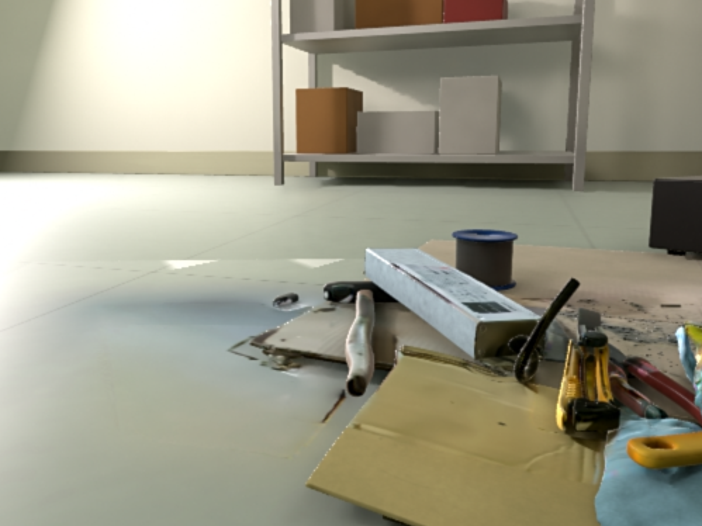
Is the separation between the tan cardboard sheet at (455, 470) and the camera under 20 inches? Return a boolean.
True
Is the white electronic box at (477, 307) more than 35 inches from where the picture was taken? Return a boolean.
False
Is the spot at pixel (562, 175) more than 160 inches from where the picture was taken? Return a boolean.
False
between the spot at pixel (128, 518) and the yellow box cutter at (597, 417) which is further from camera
The yellow box cutter at (597, 417).
